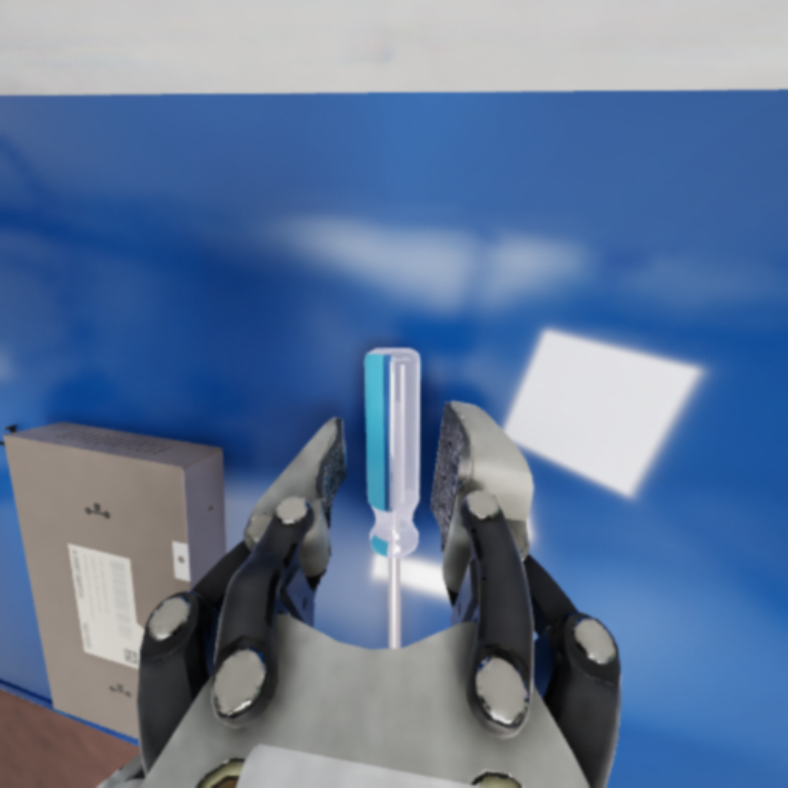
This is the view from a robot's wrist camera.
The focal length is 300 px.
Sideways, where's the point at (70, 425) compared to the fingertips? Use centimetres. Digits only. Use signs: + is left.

18.1

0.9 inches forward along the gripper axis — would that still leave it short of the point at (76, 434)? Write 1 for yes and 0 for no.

0

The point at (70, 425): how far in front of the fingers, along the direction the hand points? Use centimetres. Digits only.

2.1

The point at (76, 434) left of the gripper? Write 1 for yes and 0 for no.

1

